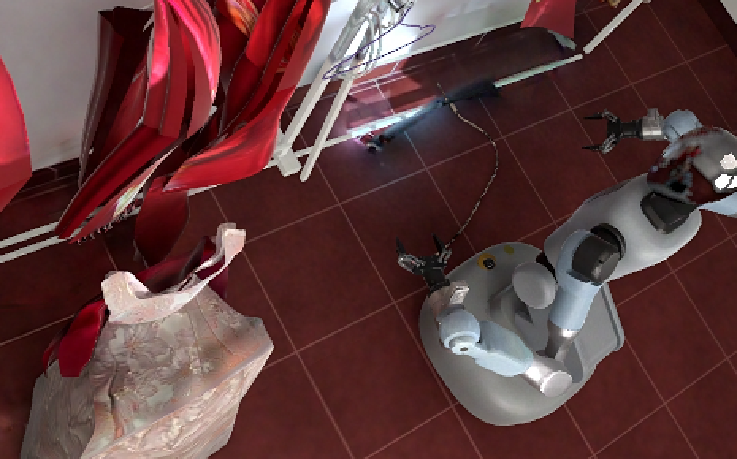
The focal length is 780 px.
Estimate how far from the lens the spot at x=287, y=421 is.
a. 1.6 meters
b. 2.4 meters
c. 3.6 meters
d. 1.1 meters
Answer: b.
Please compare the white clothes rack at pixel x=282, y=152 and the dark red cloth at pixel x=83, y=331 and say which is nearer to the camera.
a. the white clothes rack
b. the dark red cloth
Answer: b.
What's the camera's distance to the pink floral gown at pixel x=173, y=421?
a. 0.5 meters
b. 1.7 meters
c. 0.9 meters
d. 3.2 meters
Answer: b.
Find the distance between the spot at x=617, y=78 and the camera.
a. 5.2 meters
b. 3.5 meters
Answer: b.
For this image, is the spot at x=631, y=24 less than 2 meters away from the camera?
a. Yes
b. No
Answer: b.
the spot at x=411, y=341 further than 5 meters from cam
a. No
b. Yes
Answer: a.
